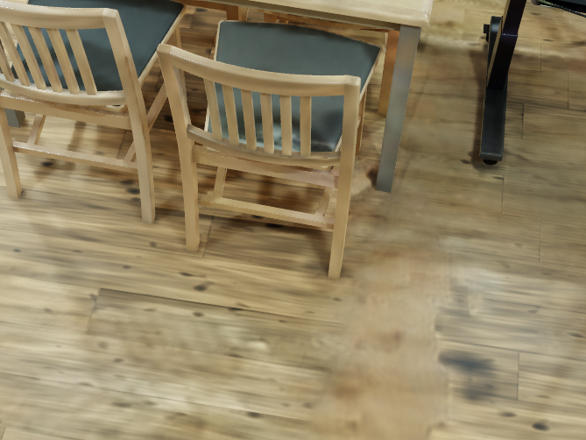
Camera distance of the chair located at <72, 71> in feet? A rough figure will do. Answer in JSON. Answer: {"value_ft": 8}
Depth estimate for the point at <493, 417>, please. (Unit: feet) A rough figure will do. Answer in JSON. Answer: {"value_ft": 9}
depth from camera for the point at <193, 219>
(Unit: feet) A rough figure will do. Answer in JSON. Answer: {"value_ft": 9}
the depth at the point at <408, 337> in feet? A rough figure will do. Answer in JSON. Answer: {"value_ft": 9}
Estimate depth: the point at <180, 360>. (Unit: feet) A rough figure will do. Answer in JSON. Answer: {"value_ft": 9}
